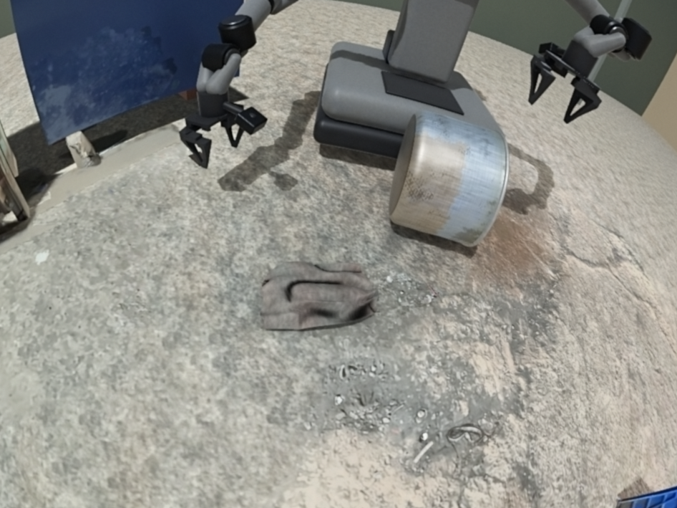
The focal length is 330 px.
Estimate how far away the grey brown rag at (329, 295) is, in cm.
56.7
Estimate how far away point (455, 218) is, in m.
0.554
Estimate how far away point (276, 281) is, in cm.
54.2
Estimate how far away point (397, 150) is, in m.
0.747
